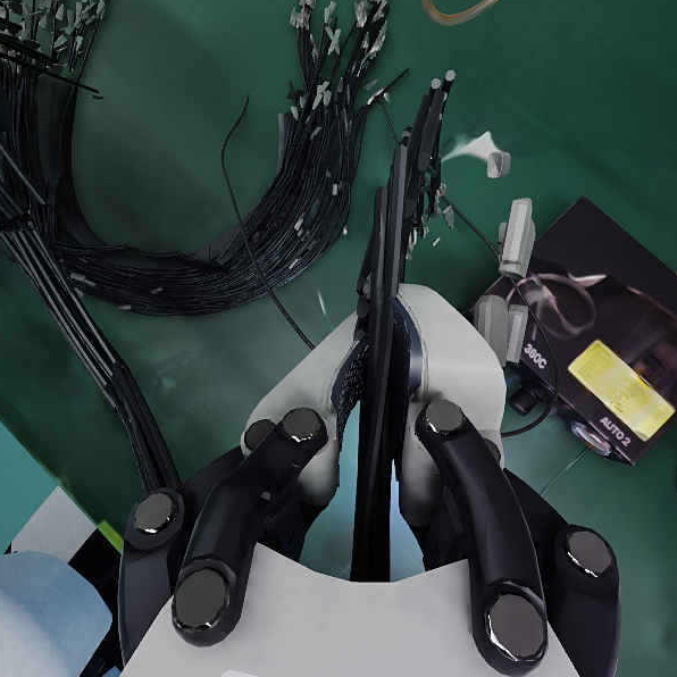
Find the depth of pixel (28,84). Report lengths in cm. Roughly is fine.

59cm.

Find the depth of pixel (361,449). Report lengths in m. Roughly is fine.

0.12m.

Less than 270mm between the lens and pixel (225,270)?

Nope.

